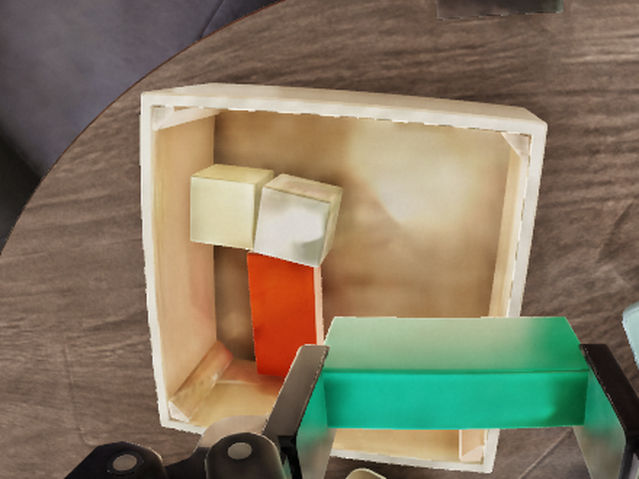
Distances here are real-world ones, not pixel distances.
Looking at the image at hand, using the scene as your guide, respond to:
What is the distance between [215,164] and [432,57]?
100 millimetres

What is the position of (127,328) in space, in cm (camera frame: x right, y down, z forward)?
(-10.0, 4.5, 29.8)

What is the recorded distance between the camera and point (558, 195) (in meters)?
0.233

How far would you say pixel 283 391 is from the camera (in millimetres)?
113

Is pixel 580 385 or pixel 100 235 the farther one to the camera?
pixel 100 235

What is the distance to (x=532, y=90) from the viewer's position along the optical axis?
0.732 ft

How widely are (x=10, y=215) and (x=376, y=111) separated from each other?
2.952 feet

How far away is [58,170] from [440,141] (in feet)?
0.607

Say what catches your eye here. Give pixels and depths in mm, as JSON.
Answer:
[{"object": "green block", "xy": [423, 394], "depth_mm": 118}, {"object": "plain block", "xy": [215, 215], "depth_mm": 234}]

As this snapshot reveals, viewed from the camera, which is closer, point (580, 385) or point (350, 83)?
point (580, 385)

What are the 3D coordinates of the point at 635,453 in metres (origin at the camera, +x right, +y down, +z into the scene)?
(0.052, 0.037, 0.087)

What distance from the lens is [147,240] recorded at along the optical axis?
0.208m

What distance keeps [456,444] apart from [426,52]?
0.508ft

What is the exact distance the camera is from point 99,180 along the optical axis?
277mm

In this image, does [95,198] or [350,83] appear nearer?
[350,83]

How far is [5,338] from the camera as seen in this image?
1.059 feet

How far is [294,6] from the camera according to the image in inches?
9.23

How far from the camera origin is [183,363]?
244mm
